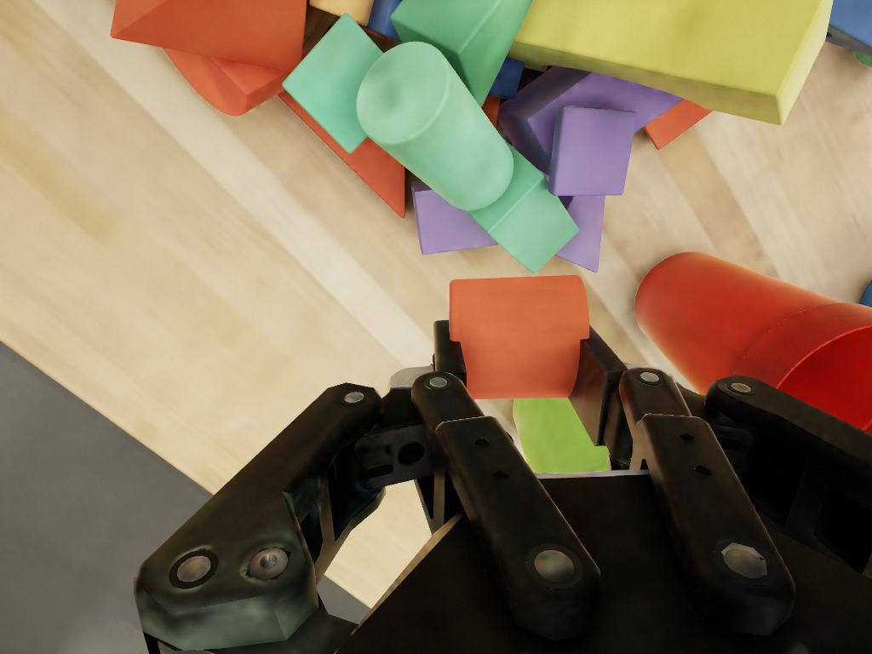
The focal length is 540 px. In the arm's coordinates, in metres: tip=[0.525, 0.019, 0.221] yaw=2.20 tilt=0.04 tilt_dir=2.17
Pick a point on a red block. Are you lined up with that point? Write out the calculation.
Red block: at (228, 83)
Going straight down, the gripper lands at: (453, 236)
Gap right in the picture ~ -0.103 m
Gap up in the picture ~ 0.076 m
Picture right, in the arm's axes = (cos(yaw), sin(yaw)) = (cos(2.20), sin(2.20)) = (-0.589, 0.808)
Picture up, in the arm's axes = (-sin(yaw), cos(yaw)) = (-0.808, -0.589)
Move = gap right * picture right + gap up * picture up = -0.103 * (-0.589, 0.808) + 0.076 * (-0.808, -0.589) = (-0.001, -0.128) m
New position = tip + move = (0.525, 0.019) + (-0.001, -0.128) = (0.524, -0.109) m
Length of the move = sqrt((-0.001)**2 + (-0.128)**2) = 0.128 m
Lined up (within 0.02 m)? 0.128 >= 0.02, so no
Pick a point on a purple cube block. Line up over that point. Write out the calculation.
Purple cube block: at (582, 160)
Going straight down, the gripper lands at: (453, 236)
Gap right in the picture ~ 0.049 m
Gap up in the picture ~ 0.046 m
Picture right, in the arm's axes = (cos(yaw), sin(yaw)) = (cos(2.20), sin(2.20)) = (-0.589, 0.808)
Picture up, in the arm's axes = (-sin(yaw), cos(yaw)) = (-0.808, -0.589)
Move = gap right * picture right + gap up * picture up = 0.049 * (-0.589, 0.808) + 0.046 * (-0.808, -0.589) = (-0.066, 0.012) m
New position = tip + move = (0.525, 0.019) + (-0.066, 0.012) = (0.459, 0.031) m
Length of the move = sqrt((-0.066)**2 + 0.012**2) = 0.067 m
Lined up before moving (within 0.02 m)? 0.067 >= 0.02, so no
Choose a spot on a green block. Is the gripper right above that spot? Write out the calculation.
Green block: at (458, 139)
Going straight down, the gripper lands at: (453, 236)
Gap right in the picture ~ -0.009 m
Gap up in the picture ~ 0.057 m
Picture right, in the arm's axes = (cos(yaw), sin(yaw)) = (cos(2.20), sin(2.20)) = (-0.589, 0.808)
Picture up, in the arm's axes = (-sin(yaw), cos(yaw)) = (-0.808, -0.589)
Move = gap right * picture right + gap up * picture up = -0.009 * (-0.589, 0.808) + 0.057 * (-0.808, -0.589) = (-0.041, -0.041) m
New position = tip + move = (0.525, 0.019) + (-0.041, -0.041) = (0.484, -0.022) m
Length of the move = sqrt((-0.041)**2 + (-0.041)**2) = 0.058 m
Lined up (within 0.02 m)? 0.058 >= 0.02, so no
